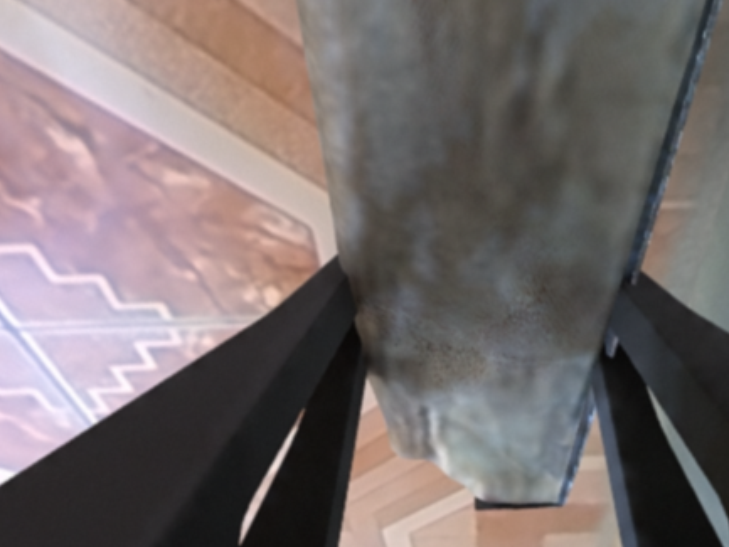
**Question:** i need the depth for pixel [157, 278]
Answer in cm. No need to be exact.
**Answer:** The camera is 26 centimetres from pixel [157, 278].

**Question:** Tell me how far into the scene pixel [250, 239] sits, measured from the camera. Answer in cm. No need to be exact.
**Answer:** Approximately 23 centimetres.

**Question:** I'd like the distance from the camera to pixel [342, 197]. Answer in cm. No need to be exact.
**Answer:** I'd say 8 centimetres.

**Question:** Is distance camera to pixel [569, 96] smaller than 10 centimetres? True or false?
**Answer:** true

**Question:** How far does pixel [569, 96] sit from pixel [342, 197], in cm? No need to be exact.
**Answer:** Estimated: 3 centimetres.

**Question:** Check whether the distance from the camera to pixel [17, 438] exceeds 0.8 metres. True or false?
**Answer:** false

